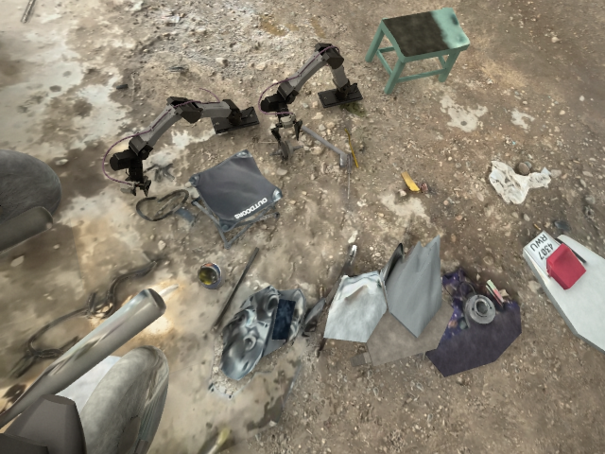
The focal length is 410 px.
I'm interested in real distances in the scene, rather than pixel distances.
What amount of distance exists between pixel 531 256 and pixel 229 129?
5.249ft

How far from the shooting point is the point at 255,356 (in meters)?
1.679

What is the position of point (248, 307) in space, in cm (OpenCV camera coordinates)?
(-23.0, 34.2, 175.6)

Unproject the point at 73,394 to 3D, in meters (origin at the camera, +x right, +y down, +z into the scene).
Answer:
(-0.875, 0.641, 1.584)

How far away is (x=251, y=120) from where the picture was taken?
207.4cm

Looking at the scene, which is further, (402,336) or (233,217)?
(233,217)

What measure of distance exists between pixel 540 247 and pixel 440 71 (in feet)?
3.493

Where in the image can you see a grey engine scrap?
[237,351]

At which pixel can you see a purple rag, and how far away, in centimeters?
[470,340], 184.6 centimeters

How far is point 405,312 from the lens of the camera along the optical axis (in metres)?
1.573

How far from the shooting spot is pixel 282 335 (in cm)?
168.5

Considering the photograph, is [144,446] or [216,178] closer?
[144,446]

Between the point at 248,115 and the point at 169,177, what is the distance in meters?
0.489

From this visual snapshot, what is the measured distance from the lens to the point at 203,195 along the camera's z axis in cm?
173.2

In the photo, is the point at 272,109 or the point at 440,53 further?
the point at 440,53

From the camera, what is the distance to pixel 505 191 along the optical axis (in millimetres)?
2148

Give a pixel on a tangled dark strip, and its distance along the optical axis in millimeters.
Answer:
(31, 350), 1630 millimeters

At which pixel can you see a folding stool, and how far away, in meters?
(239, 176), 1.794 meters

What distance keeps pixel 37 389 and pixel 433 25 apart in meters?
2.295

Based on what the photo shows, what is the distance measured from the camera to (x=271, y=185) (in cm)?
177.8

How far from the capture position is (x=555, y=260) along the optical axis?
1.951 metres
